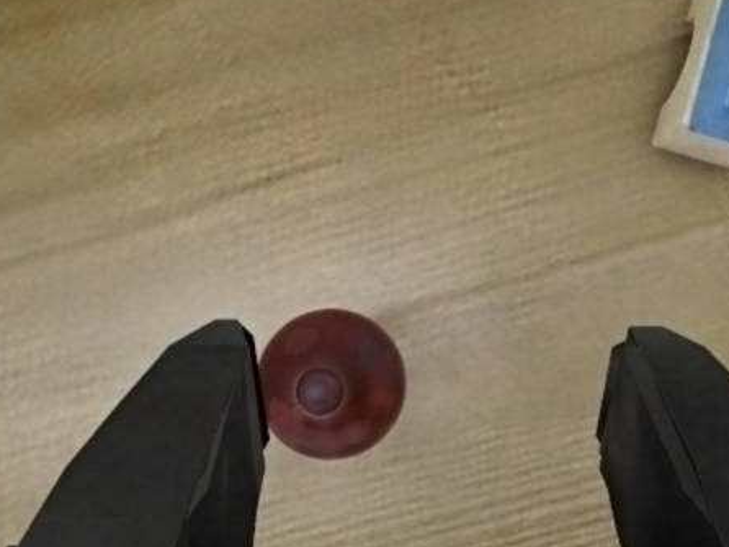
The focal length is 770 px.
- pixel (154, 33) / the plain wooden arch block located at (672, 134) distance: 18.2 cm
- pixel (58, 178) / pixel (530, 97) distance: 16.8 cm
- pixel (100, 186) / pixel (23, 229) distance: 3.0 cm
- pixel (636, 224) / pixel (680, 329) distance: 4.0 cm
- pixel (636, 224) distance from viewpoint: 26.8 cm
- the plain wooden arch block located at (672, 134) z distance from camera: 25.2 cm
